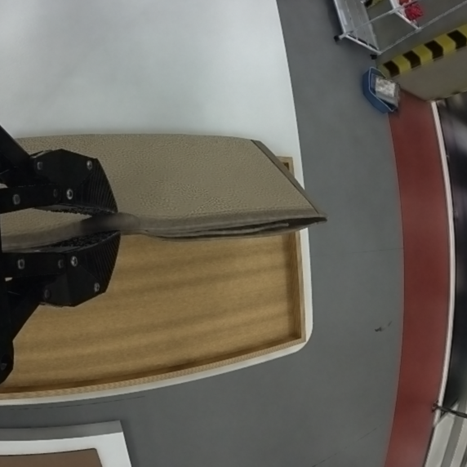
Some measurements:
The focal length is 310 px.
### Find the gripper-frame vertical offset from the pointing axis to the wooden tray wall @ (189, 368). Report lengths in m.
down: 0.174

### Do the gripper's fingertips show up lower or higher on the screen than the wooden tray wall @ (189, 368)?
Higher.

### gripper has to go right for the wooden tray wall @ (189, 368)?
Yes.

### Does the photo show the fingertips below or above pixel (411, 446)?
Above.

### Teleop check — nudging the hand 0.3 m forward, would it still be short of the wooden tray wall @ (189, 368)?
No.

